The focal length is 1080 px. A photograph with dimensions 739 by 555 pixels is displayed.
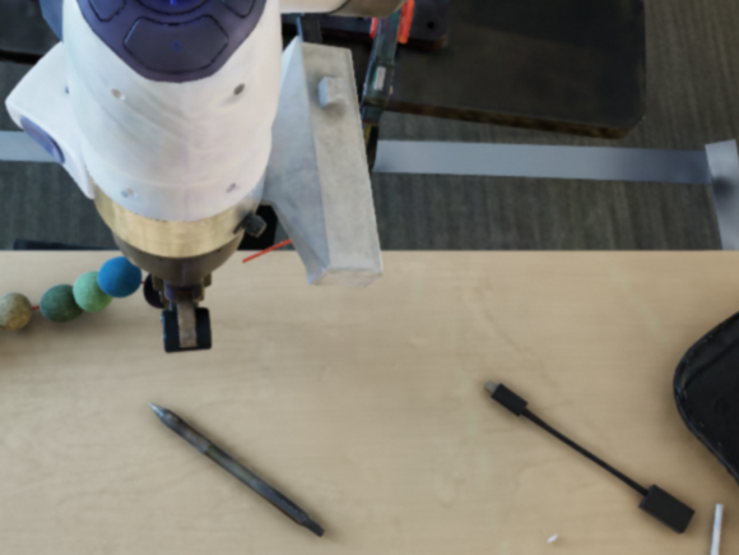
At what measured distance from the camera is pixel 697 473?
0.76 metres

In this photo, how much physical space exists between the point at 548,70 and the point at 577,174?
91.6 centimetres

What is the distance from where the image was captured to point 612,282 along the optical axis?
0.80 meters

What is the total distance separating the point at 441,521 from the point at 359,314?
0.15 metres

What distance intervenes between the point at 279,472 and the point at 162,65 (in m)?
0.40

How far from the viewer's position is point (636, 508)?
0.75 metres

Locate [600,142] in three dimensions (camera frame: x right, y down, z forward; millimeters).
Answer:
(363, -212, 1716)

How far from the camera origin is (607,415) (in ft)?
2.52

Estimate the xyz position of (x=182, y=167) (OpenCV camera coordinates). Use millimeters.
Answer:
(-76, -44, 435)

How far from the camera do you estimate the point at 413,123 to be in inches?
66.04

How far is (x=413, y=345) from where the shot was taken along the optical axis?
2.502 ft

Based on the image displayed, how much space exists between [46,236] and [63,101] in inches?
41.57

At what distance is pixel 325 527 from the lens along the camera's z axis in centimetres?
71.0

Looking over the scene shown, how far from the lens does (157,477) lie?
2.309ft

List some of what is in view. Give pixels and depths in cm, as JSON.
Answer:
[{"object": "pen", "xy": [286, 505], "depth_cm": 69.8}]

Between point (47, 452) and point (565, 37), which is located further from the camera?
point (565, 37)

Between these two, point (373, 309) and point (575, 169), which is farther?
point (575, 169)

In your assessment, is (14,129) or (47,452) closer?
(47,452)
